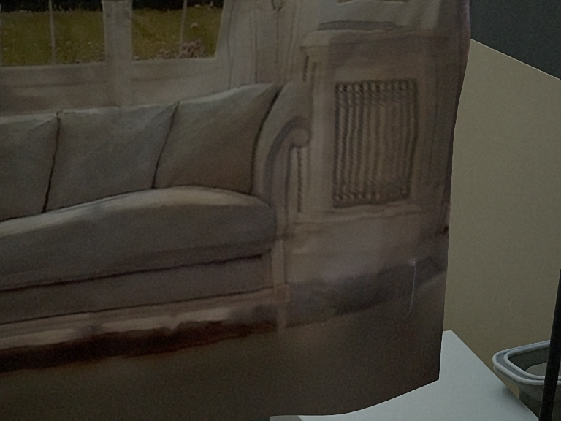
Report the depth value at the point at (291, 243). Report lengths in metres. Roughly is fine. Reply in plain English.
The camera's distance to the point at (291, 243) comes out to 2.8 metres.
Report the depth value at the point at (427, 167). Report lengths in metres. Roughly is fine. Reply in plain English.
The camera's distance to the point at (427, 167) comes out to 2.9 metres.
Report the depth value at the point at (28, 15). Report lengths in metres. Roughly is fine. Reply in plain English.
The camera's distance to the point at (28, 15) comes out to 2.4 metres.
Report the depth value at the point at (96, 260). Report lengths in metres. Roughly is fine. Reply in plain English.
The camera's distance to the point at (96, 260) comes out to 2.6 metres.
